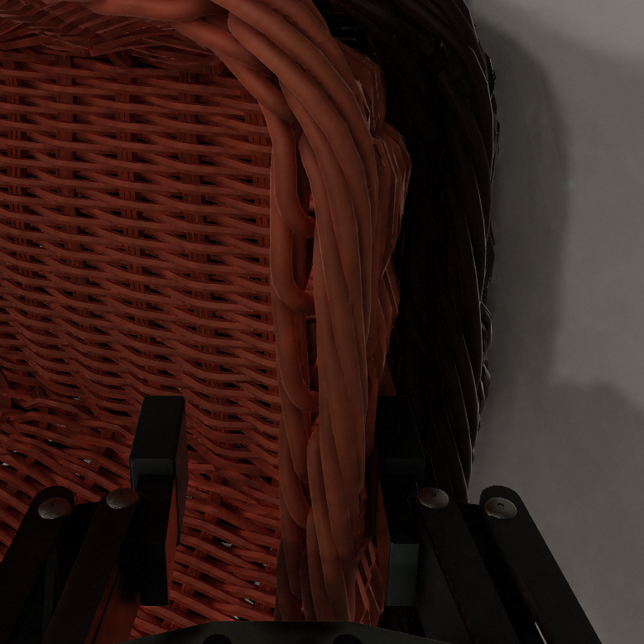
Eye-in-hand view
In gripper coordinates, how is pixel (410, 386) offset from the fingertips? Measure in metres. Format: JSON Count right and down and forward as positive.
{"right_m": 0.027, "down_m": 0.000, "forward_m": 0.019}
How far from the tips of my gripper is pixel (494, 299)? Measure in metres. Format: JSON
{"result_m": 0.132}
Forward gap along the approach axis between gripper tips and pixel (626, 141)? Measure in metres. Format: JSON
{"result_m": 0.098}
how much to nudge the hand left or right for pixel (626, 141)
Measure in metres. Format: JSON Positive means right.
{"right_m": 0.096}
